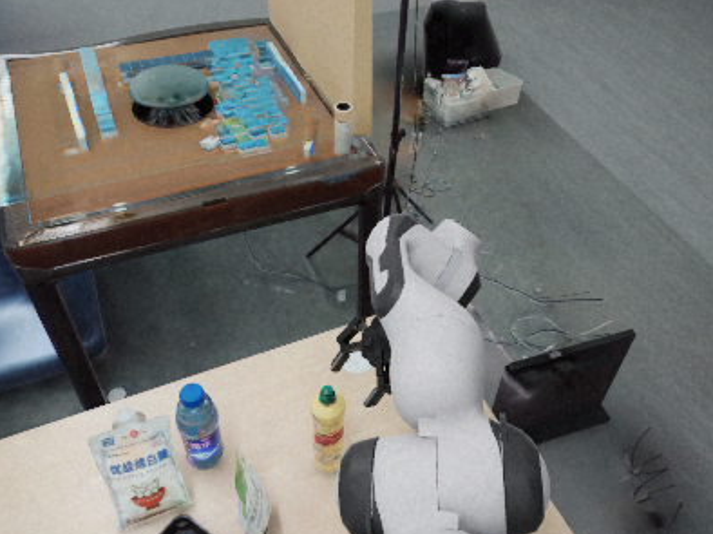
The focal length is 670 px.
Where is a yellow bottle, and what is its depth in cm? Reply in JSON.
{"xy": [326, 449], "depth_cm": 119.1}
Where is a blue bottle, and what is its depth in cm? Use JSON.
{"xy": [198, 446], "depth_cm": 117.1}
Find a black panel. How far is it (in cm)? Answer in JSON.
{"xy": [563, 399], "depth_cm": 206.4}
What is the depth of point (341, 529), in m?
1.181
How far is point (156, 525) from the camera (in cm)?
116.3
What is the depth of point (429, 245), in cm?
98.0
